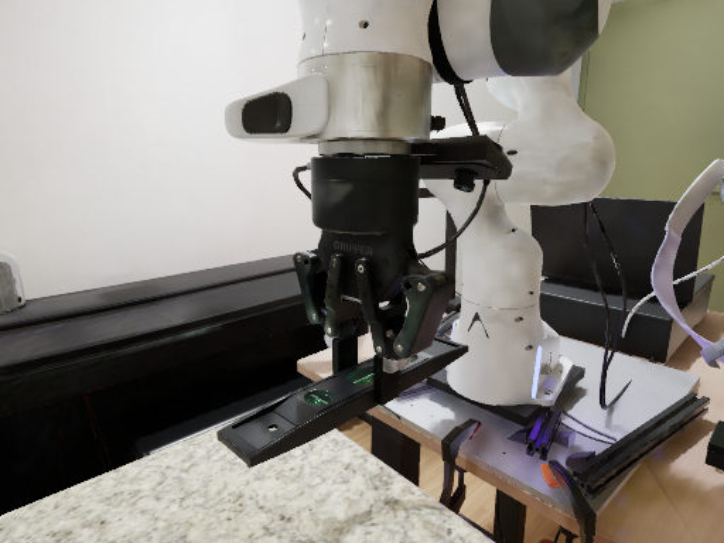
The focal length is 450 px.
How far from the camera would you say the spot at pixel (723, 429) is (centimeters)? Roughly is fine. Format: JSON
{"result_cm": 59}

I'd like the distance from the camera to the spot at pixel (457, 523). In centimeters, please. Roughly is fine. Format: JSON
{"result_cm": 43}

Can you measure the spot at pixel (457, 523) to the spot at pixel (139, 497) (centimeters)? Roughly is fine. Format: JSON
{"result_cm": 33}

